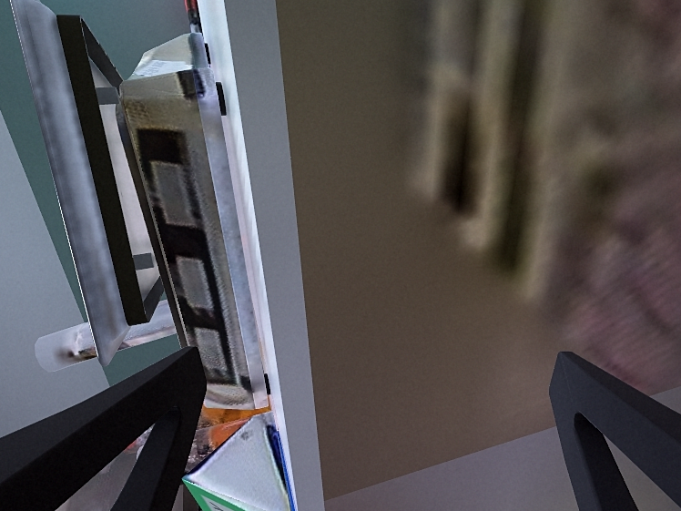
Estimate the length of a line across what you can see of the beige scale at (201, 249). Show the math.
Real size ≈ 41.4 cm
Edge pixels: (160, 45), (217, 407)
Size in pixels = √((217 − 160)² + (407 − 45)²) = 366 px
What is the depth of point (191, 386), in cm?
10.9
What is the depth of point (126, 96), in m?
0.332
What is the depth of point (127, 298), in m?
0.305
